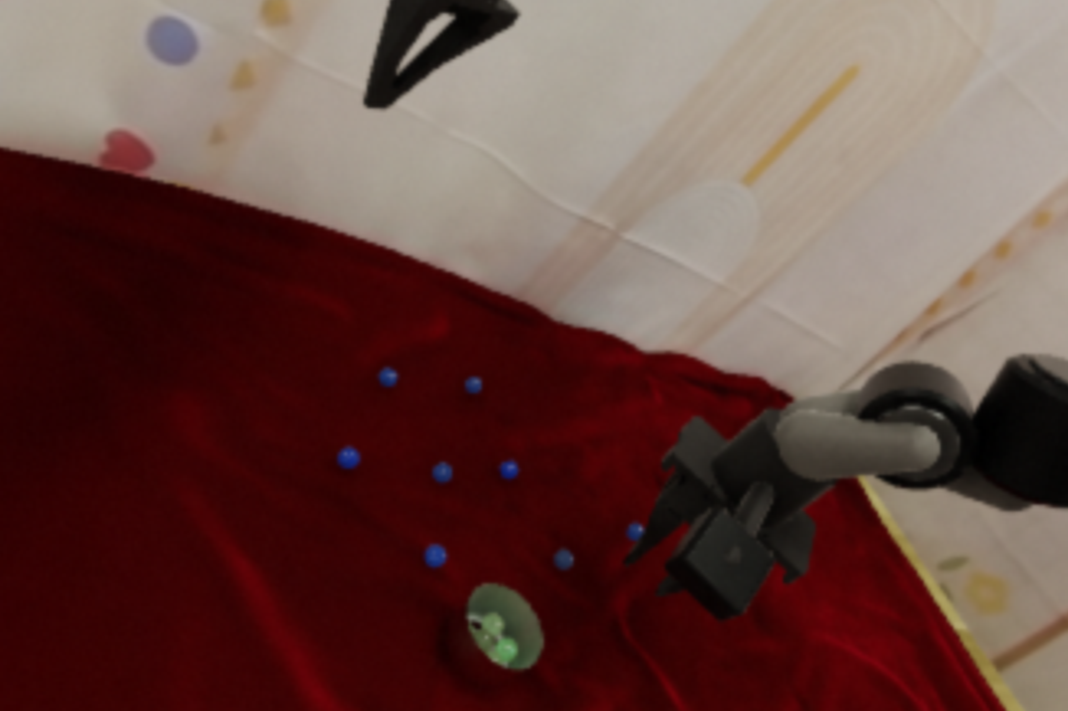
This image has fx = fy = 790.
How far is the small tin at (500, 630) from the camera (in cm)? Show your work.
Physical size: about 5.7 cm
Endpoints: (460, 671), (527, 604)
Apparent size = sqrt((527 - 460)^2 + (671 - 604)^2) = 95 px
Distance = focal length * physical size / apparent size = 790 * 5.7 / 95 = 47.4 cm
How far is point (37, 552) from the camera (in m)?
0.370
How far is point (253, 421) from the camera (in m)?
0.498
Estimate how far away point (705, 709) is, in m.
0.547
